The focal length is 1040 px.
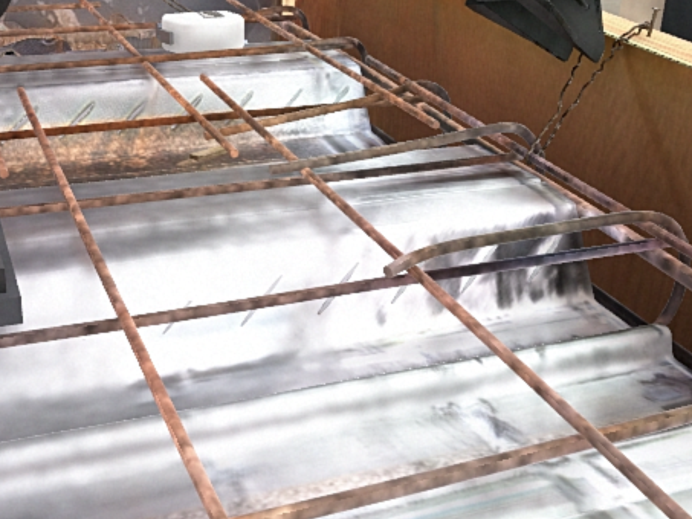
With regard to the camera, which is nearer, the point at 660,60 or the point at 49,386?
the point at 49,386

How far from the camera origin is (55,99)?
0.838m

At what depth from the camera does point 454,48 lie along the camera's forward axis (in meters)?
0.908

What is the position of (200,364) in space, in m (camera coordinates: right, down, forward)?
(-0.079, 0.057, 0.562)

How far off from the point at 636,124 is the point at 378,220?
199 millimetres

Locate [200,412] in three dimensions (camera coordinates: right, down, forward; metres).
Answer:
(-0.070, 0.074, 0.496)

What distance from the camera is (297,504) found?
1.183ft

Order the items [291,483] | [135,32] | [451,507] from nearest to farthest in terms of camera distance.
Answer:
[451,507] → [291,483] → [135,32]

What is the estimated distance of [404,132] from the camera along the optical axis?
40.33 inches

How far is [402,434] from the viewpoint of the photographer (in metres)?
0.513

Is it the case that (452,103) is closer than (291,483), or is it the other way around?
(291,483)

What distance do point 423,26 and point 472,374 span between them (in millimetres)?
491

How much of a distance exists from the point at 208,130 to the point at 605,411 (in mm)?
348

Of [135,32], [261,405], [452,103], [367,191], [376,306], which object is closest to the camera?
[261,405]

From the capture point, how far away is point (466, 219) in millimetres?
635

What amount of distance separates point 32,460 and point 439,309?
0.258m

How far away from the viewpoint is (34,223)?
59.3 centimetres

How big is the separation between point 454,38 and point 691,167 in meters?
0.311

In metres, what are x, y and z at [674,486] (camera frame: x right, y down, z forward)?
(0.129, 0.089, 0.414)

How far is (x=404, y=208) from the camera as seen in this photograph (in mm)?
640

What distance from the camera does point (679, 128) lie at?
658mm

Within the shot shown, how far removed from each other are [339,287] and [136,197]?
0.540ft
